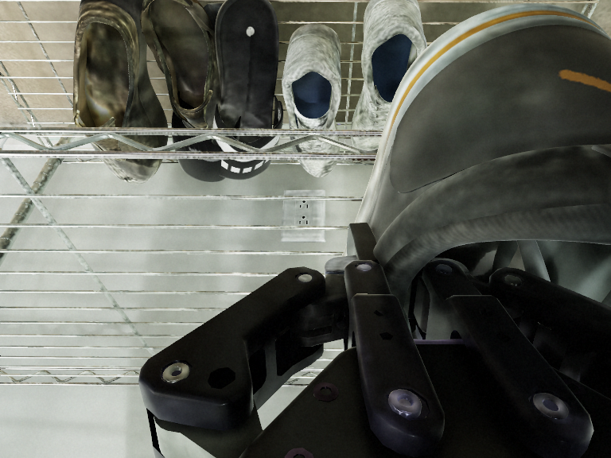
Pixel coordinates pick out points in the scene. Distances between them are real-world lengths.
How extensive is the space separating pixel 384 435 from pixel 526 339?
0.041 metres

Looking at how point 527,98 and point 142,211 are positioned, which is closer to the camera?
point 527,98

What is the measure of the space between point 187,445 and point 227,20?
0.575 m

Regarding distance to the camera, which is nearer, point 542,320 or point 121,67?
point 542,320

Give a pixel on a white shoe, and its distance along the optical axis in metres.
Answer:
(317, 89), 0.662 metres

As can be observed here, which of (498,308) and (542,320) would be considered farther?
(542,320)

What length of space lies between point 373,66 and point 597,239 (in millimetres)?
604

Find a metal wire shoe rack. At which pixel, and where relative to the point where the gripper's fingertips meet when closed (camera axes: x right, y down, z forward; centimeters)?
[161, 153], offset (-11.0, -4.9, 5.6)

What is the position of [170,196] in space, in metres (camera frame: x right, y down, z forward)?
(-0.084, -0.021, 0.254)

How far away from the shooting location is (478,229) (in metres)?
0.095

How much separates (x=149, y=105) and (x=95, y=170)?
28.5 cm

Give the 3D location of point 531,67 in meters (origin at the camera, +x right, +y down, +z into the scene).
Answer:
(0.057, -0.041, 0.103)

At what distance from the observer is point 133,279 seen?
0.696m

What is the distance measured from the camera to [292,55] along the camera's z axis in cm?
56.8

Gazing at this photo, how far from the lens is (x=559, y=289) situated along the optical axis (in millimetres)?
114

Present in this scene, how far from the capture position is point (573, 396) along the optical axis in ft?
0.240

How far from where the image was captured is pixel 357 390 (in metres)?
0.084

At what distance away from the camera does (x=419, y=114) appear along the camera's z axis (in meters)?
0.124

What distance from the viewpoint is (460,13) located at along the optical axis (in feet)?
2.381
